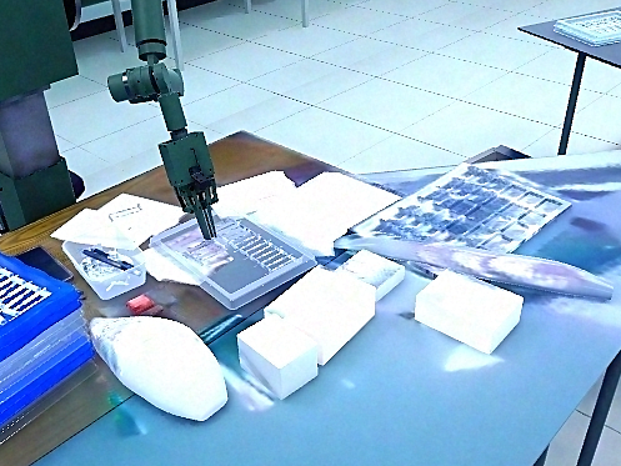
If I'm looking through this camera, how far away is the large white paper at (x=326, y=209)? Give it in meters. 1.6m
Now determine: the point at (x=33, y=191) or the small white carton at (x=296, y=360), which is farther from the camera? the point at (x=33, y=191)
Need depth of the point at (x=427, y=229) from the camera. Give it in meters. 1.5m
